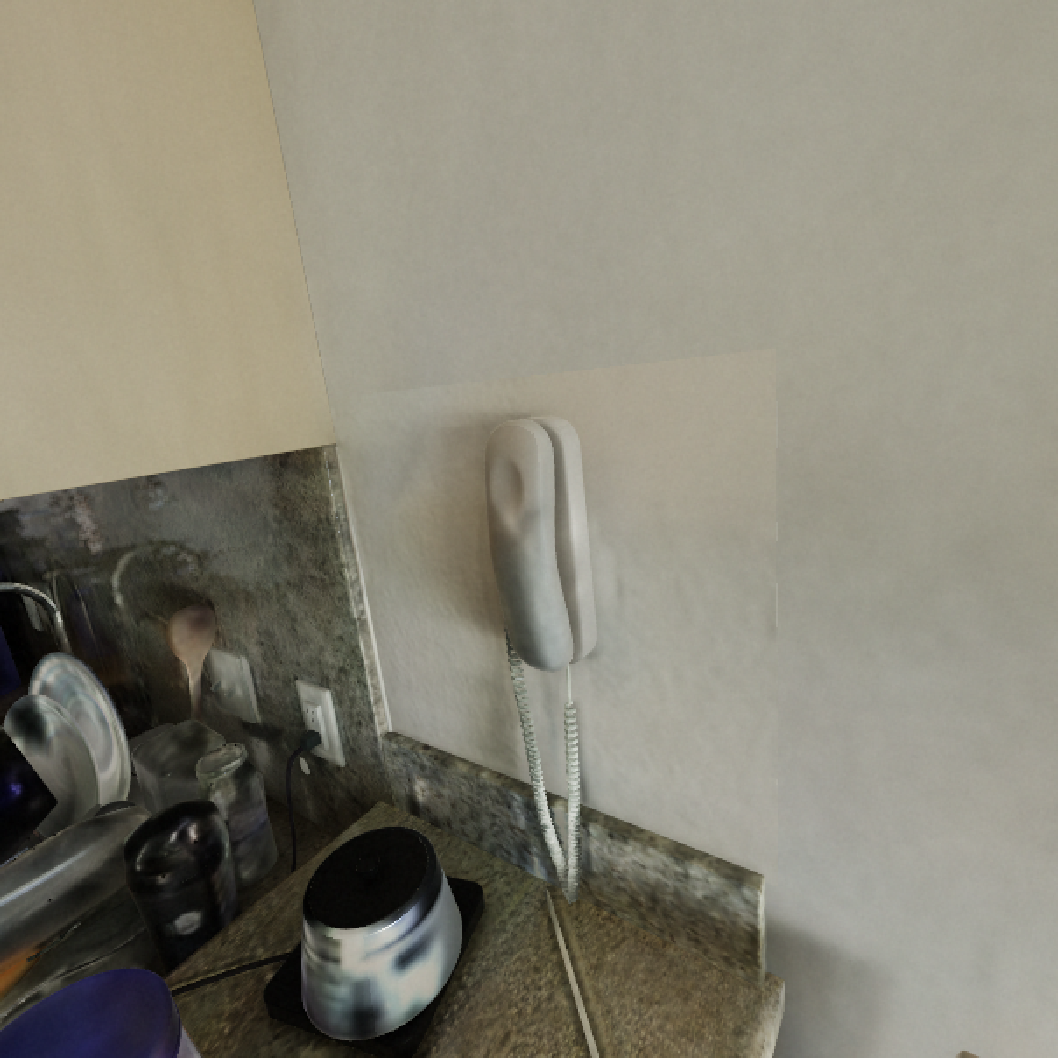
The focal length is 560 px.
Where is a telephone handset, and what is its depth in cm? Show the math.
Position in the image: (508, 503)
Edges: (513, 420), (538, 669)
Apparent span = √((538 − 513)² + (669 − 420)²) = 250 px
Real span ≈ 20.6 cm
Depth = focal length × real span ÷ apparent span = 560 × 20.6 ÷ 250 = 46.1 cm
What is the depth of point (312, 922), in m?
0.452
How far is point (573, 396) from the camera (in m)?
0.447
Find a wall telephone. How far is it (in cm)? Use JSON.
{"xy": [575, 556], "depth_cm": 45.4}
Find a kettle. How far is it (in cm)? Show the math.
Position in the image: (354, 980)
Edges: (301, 933), (462, 933)
Apparent span = 462 − 301 = 161 px
Real span ≈ 13.8 cm
Depth = focal length × real span ÷ apparent span = 560 × 13.8 ÷ 161 = 48.0 cm
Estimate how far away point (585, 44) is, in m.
0.375
